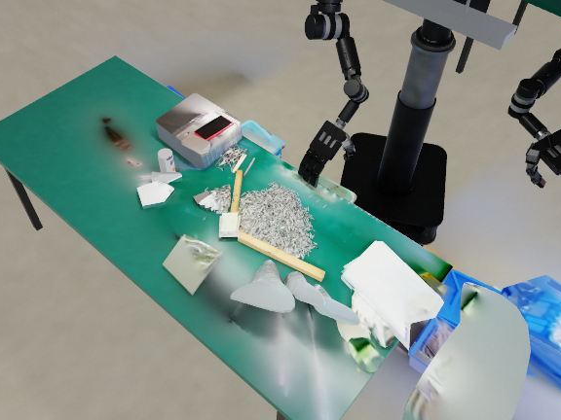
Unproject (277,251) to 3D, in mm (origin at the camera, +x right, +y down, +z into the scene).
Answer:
(-14, 164, 2222)

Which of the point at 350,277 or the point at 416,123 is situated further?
the point at 416,123

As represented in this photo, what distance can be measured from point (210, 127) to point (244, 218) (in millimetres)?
478

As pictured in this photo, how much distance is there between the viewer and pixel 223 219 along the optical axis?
231.4 cm

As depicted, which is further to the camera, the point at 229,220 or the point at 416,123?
the point at 416,123

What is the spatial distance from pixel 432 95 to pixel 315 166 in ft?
1.971

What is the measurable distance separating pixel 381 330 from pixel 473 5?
1.223 metres

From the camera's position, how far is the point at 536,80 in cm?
201.8

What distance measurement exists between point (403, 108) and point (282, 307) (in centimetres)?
111.6

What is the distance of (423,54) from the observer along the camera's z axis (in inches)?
90.57

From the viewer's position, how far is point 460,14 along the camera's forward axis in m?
1.382

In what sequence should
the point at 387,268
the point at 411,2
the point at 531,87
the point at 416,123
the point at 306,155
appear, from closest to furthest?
the point at 411,2, the point at 531,87, the point at 387,268, the point at 306,155, the point at 416,123

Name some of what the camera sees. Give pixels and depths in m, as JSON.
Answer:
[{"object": "red cased phone", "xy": [217, 123], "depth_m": 2.546}, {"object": "flat white block", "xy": [162, 192], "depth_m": 2.397}, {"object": "large grey-brown box", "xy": [169, 125], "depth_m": 2.549}, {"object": "wooden bar", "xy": [293, 263], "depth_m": 2.187}]

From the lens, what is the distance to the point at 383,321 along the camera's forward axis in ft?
6.741

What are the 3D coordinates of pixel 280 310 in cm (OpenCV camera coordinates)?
(-0.2, 34.8, 193.8)

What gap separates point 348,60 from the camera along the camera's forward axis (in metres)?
2.253

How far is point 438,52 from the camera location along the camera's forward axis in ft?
7.420

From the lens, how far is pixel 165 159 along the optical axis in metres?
2.398
